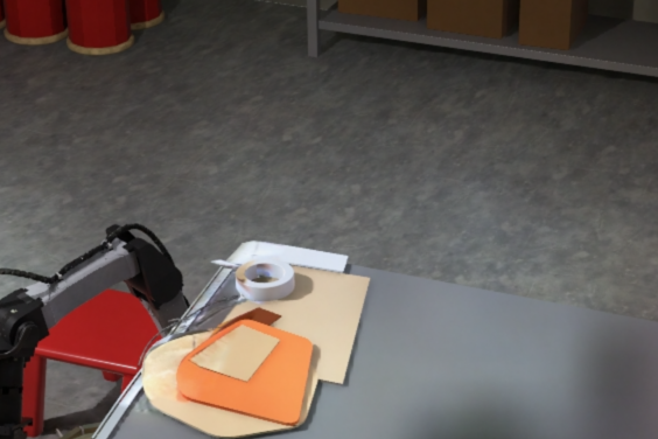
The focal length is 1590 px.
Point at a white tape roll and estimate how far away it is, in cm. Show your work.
Location: (250, 271)
Opposite edges: (235, 280), (293, 280)
Size in pixels = 293 - 235 = 58 px
Real size: about 8.6 cm
Depth = focal length * real size / size in pixels = 1590 * 8.6 / 58 = 235.8 cm
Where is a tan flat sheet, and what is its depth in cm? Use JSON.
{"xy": [314, 295], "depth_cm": 237.2}
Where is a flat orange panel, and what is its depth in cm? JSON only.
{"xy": [267, 387], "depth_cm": 213.6}
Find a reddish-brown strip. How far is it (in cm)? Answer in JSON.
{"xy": [260, 314], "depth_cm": 231.5}
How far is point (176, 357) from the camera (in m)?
2.205
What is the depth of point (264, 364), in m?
2.183
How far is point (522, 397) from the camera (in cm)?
214.4
